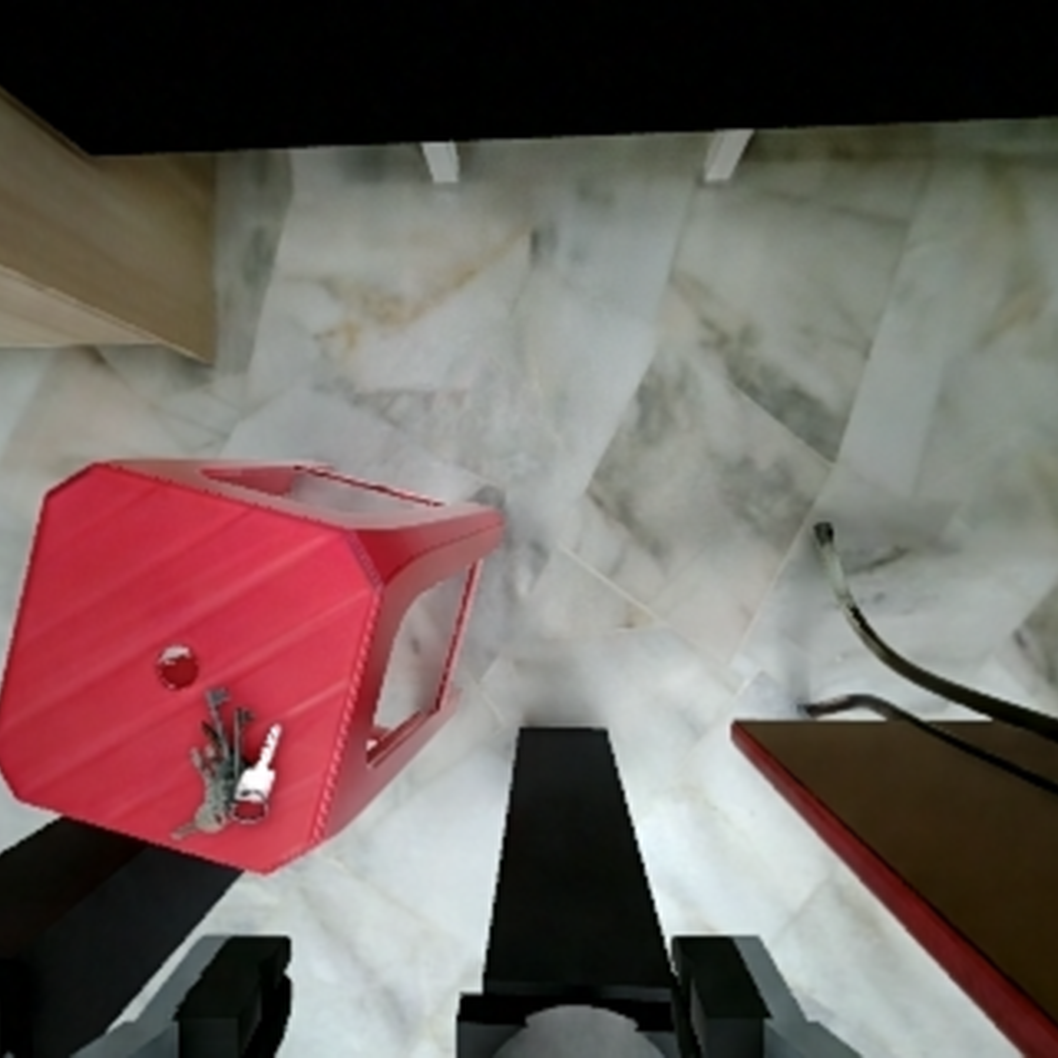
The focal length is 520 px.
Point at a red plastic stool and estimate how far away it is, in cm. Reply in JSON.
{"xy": [110, 570], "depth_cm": 39.3}
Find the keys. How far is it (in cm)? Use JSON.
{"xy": [236, 768], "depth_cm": 37.4}
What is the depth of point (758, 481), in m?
0.80
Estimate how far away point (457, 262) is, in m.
0.82
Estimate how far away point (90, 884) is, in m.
0.47
